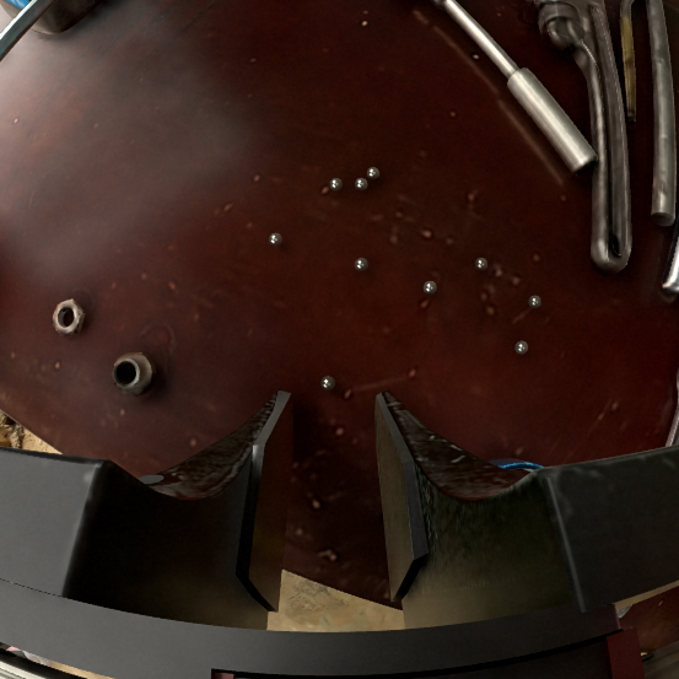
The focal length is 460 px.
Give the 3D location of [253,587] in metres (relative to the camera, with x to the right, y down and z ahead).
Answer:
(-0.016, 0.049, 0.080)

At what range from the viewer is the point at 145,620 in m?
0.03

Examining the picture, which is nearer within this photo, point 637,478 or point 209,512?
point 637,478

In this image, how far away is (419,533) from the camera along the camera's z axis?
0.258 feet

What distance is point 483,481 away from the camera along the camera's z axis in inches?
2.69

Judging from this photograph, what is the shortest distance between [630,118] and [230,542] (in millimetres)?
228

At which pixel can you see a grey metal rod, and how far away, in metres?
(666,103), 0.162 metres

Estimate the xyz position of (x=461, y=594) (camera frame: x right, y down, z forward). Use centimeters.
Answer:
(1.7, 3.5, 5.5)

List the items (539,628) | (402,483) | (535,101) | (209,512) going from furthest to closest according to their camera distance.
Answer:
(535,101) > (402,483) > (209,512) > (539,628)

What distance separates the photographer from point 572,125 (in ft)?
0.50

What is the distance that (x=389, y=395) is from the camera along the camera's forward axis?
0.14 metres

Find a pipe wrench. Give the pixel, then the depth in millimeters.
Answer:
[553, 10], 161 millimeters

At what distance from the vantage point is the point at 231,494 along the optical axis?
7.4cm

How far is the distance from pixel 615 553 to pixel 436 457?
59 millimetres

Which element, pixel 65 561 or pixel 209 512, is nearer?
pixel 65 561

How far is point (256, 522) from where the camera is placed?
0.268 feet

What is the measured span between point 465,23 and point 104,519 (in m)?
0.22

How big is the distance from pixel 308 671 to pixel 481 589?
0.03 m

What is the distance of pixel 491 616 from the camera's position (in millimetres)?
42
